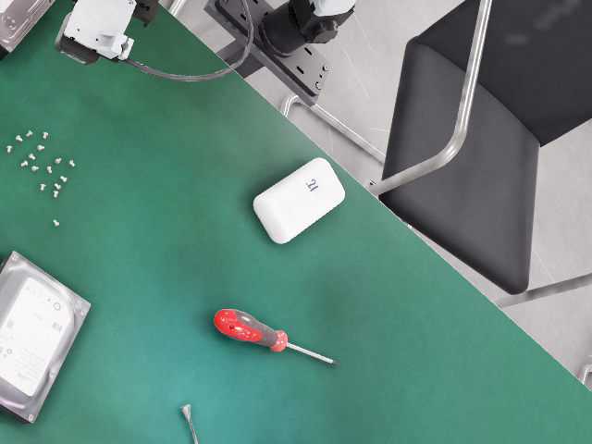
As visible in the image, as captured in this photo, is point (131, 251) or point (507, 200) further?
point (507, 200)

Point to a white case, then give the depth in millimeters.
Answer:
(277, 205), 1176 millimeters

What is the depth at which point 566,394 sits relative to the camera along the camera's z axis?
1546mm

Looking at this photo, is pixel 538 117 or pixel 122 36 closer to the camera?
pixel 122 36

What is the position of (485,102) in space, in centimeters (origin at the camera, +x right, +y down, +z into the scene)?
(44.4, -28.1, 214.1)

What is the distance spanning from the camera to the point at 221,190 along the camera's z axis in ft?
3.808

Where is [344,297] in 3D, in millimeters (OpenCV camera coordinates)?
(67, 104, 1255)

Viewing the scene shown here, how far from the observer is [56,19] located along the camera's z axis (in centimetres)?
106.4

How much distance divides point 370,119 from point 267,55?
1.332 metres

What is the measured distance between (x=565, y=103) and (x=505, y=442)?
103.4 cm

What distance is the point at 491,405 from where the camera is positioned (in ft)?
4.606

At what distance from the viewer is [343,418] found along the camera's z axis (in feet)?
3.913

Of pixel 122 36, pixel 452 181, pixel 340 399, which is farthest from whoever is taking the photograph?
pixel 452 181

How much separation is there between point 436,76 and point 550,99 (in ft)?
1.050

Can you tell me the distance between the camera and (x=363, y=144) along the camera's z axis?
2.503 metres

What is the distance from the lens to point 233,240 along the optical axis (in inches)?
45.33

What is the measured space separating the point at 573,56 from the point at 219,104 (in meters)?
1.157

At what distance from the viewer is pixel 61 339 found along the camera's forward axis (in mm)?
936
